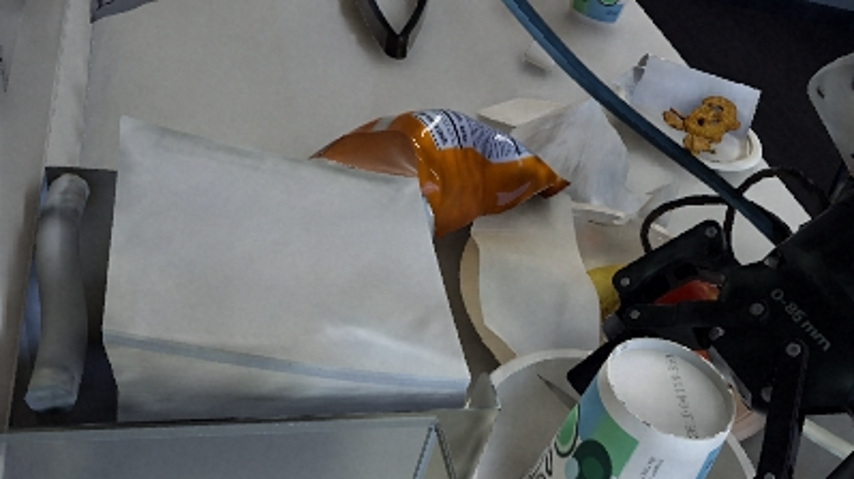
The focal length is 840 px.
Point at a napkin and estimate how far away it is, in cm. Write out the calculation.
Pixel: (281, 261)
Edges: (113, 224), (442, 279)
Size in the image = sqrt((442 - 113)^2 + (279 - 224)^2) = 334 px
Physical size: about 12.5 cm
Distance = focal length * physical size / size in the image = 840 * 12.5 / 334 = 31.4 cm
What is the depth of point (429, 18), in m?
0.828
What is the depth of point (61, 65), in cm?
41.8
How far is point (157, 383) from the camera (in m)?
0.280
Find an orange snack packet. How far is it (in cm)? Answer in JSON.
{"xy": [499, 170], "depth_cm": 55.4}
